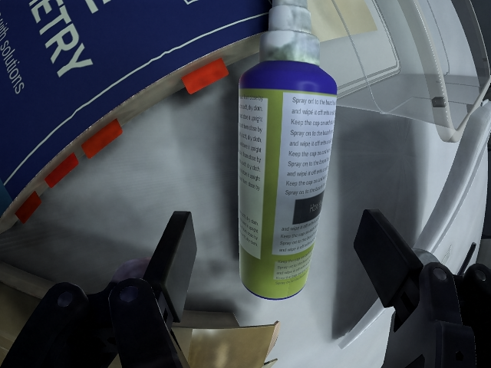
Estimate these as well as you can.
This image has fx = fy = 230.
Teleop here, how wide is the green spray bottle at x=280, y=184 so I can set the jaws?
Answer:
0.045 metres
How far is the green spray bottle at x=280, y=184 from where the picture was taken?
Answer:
0.103 metres
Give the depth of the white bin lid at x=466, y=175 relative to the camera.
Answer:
0.074 metres
